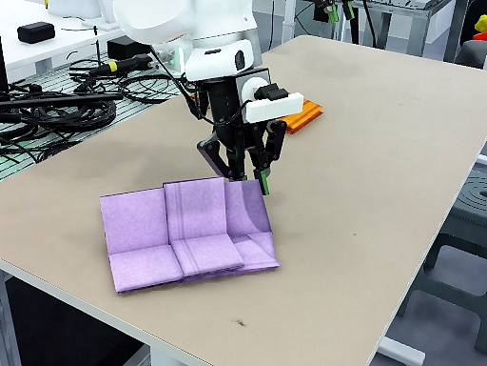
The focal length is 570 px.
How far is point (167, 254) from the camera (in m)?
0.713
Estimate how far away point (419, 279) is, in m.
1.888
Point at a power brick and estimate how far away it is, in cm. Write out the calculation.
Pixel: (48, 33)
Edge pixels: (18, 37), (55, 28)
Size in the image = √((55 - 18)² + (37 - 28)²) = 38 px
Actual size ≈ 10.9 cm
Distance from the camera = focal length × actual size / size in the image = 570 × 10.9 / 38 = 163.5 cm
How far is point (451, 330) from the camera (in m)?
1.931
